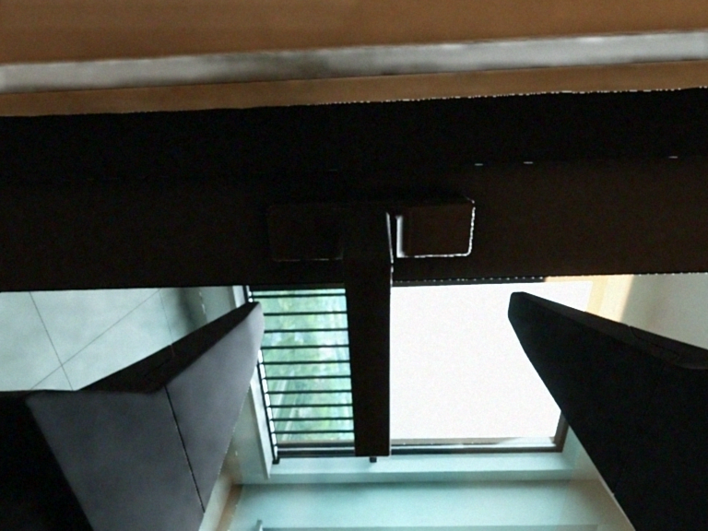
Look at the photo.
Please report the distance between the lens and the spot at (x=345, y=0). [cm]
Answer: It's roughly 8.3 centimetres from the lens.
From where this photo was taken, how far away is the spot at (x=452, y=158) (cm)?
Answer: I'd estimate 17.1 centimetres.
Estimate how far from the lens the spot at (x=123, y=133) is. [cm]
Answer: It's 16.9 centimetres away.
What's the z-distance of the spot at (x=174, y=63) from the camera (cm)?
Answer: It's roughly 9.6 centimetres from the lens.
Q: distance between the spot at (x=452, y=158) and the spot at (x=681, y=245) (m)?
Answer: Best guess: 0.152 metres.
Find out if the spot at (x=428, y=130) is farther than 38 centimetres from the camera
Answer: no
